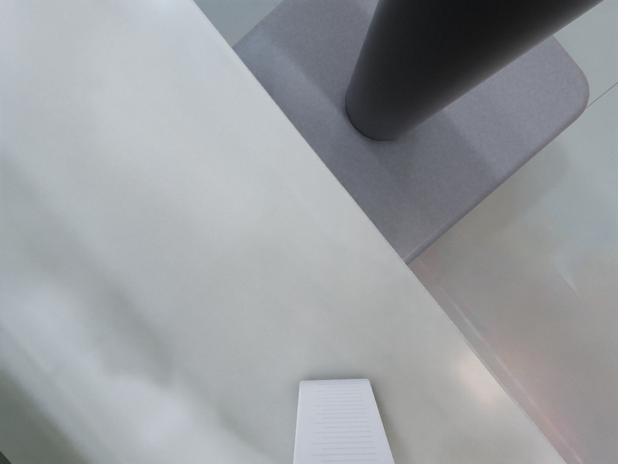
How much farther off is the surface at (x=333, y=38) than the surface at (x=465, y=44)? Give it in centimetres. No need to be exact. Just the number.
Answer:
46
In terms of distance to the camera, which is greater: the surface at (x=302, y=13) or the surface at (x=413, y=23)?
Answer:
surface at (x=302, y=13)
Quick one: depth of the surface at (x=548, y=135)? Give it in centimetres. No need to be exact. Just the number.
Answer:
78
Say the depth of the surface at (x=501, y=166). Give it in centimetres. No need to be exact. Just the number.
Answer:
79
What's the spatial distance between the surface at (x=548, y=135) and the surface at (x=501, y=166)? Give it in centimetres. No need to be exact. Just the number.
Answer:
9
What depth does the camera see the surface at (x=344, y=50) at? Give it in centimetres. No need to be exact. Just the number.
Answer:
77
